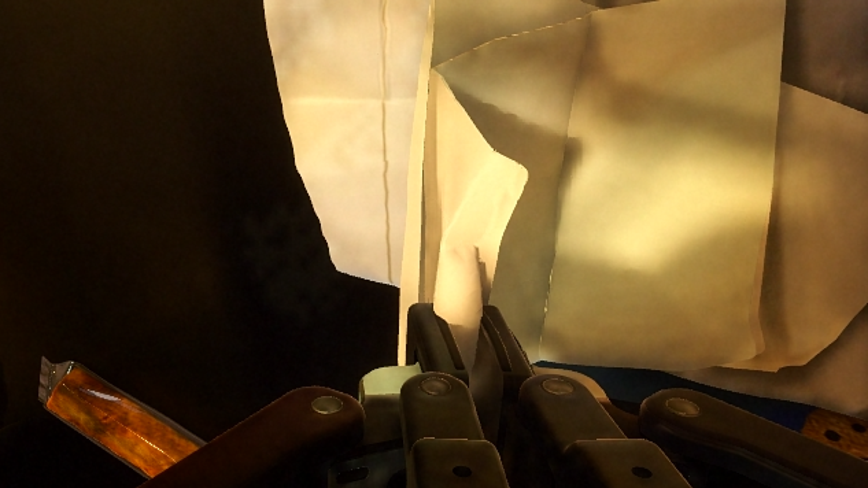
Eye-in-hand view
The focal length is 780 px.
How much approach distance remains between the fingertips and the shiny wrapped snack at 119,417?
Approximately 191 millimetres.
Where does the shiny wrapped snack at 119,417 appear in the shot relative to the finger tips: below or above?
Below.
